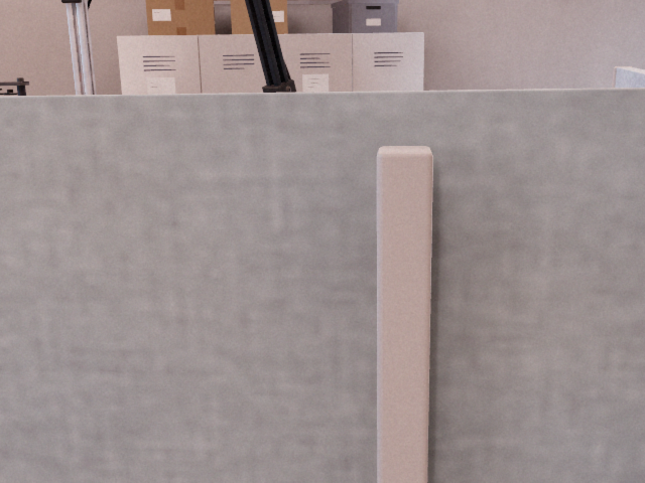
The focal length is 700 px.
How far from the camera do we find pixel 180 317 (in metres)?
0.292

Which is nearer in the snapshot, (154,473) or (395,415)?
(395,415)

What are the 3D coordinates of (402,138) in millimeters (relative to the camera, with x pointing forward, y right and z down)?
(264, 30, -39)

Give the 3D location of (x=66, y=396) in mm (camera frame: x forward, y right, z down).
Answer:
(307, -111, 67)

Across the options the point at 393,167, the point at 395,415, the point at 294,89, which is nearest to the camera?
the point at 393,167

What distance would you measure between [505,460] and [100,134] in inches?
8.35

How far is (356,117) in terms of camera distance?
26.4cm

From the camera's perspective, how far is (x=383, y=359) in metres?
0.267

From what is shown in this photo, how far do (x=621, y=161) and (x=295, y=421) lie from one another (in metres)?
0.167

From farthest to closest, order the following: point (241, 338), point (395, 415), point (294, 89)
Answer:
1. point (294, 89)
2. point (241, 338)
3. point (395, 415)

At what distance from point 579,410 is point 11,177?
0.814ft

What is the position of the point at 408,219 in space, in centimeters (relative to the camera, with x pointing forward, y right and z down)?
(25.2, 3.1, -0.8)

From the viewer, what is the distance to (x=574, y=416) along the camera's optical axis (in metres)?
0.286

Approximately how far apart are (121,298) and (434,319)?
129mm

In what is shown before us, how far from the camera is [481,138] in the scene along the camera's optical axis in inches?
10.30

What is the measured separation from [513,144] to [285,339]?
0.119m

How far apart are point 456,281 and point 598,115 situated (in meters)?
0.081

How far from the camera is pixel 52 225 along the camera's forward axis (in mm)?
288

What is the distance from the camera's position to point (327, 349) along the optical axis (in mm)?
289

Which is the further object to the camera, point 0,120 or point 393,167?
point 0,120

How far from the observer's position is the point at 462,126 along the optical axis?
0.261 metres

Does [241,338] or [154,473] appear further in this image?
[154,473]

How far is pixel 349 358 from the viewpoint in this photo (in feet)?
0.950
